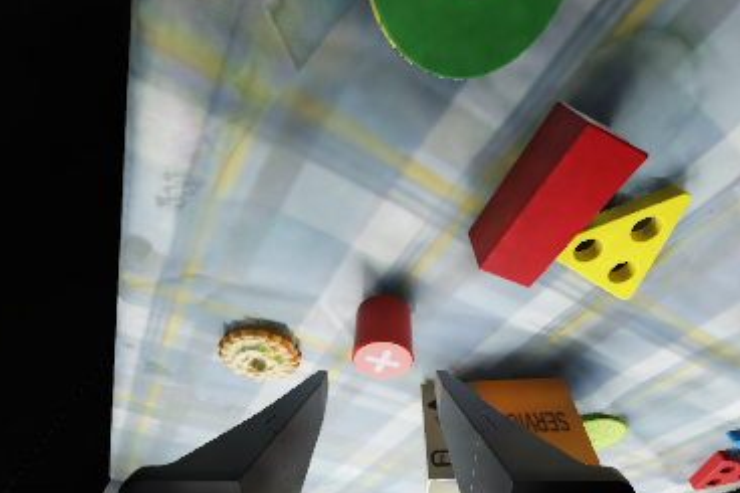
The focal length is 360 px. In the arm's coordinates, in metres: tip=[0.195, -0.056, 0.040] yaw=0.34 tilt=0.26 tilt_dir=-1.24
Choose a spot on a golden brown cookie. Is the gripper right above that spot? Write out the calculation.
Golden brown cookie: at (276, 353)
Spot straight below the gripper: (382, 361)
Gap right in the picture ≈ -0.057 m
Gap up in the picture ≈ -0.022 m (measured in the arm's xy plane; from this camera angle, the point appears above the landing spot)
Picture right, in the arm's axes = (cos(yaw), sin(yaw)) = (cos(0.34), sin(0.34)) = (0.943, 0.333)
Picture up, in the arm's axes = (-sin(yaw), cos(yaw)) = (-0.333, 0.943)
Move = gap right · picture right + gap up · picture up = -0.057 · (0.943, 0.333) + (-0.022) · (-0.333, 0.943) = (-0.046, -0.040) m
New position = tip + move = (0.195, -0.056) + (-0.046, -0.040) = (0.149, -0.096) m
Distance to move = √((-0.046)² + (-0.040)²) = 0.061 m
Lined up (within 0.02 m)? 0.061 ≥ 0.02, so no
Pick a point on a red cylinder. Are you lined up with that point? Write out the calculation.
Red cylinder: at (375, 329)
Spot straight below the gripper: (382, 361)
Gap right in the picture ≈ -0.003 m
Gap up in the picture ≈ 0.014 m
Picture right, in the arm's axes = (cos(yaw), sin(yaw)) = (cos(0.34), sin(0.34)) = (0.943, 0.333)
Picture up, in the arm's axes = (-sin(yaw), cos(yaw)) = (-0.333, 0.943)
Move = gap right · picture right + gap up · picture up = -0.003 · (0.943, 0.333) + 0.014 · (-0.333, 0.943) = (-0.007, 0.012) m
New position = tip + move = (0.195, -0.056) + (-0.007, 0.012) = (0.188, -0.044) m
Distance to move = √((-0.007)² + 0.012²) = 0.014 m
Lined up (within 0.02 m)? 0.014 < 0.02, so yes
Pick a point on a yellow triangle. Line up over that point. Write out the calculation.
Yellow triangle: at (668, 202)
Spot straight below the gripper: (382, 361)
Gap right in the picture ≈ 0.109 m
Gap up in the picture ≈ 0.068 m
Picture right, in the arm's axes = (cos(yaw), sin(yaw)) = (cos(0.34), sin(0.34)) = (0.943, 0.333)
Picture up, in the arm's axes = (-sin(yaw), cos(yaw)) = (-0.333, 0.943)
Move = gap right · picture right + gap up · picture up = 0.109 · (0.943, 0.333) + 0.068 · (-0.333, 0.943) = (0.080, 0.100) m
New position = tip + move = (0.195, -0.056) + (0.080, 0.100) = (0.275, 0.044) m
Distance to move = √(0.080² + 0.100²) = 0.128 m
Lined up to begin with (within 0.02 m)? 0.128 ≥ 0.02, so no
